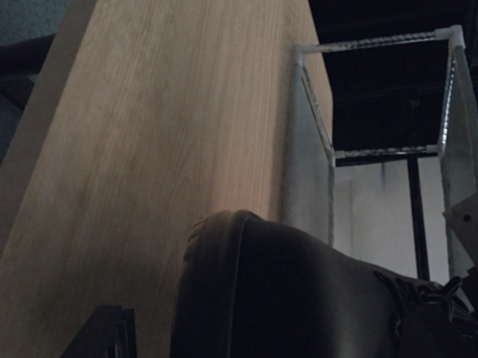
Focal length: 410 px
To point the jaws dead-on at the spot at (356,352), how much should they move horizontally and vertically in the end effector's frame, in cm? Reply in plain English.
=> Adjust 3.0 cm to the right and 1.7 cm down.
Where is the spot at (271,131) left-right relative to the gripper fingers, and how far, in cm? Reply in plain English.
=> For the spot at (271,131): 0.9 cm to the right.
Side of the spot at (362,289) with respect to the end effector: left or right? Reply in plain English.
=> Right, I think.
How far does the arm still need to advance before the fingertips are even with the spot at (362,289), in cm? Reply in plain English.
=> Estimated 3.8 cm.
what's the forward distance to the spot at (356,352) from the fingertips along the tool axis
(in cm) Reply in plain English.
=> Roughly 2.1 cm.
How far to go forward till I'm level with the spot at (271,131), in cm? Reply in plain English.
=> Around 32.2 cm to go.
